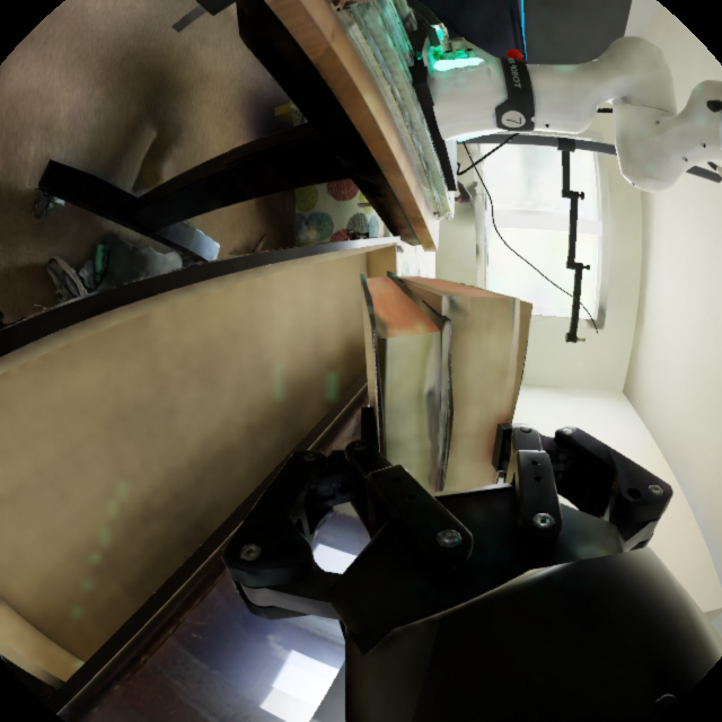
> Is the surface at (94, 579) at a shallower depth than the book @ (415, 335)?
No.
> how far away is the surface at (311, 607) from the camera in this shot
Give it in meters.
0.064 m from the camera.
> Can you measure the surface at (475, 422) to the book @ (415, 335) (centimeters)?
About 5.0 cm apart.
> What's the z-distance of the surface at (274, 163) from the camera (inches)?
Its depth is about 16.9 in.
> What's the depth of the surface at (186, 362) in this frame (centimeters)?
About 27.9 cm.
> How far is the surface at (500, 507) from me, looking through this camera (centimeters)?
Maybe 8.1 cm.
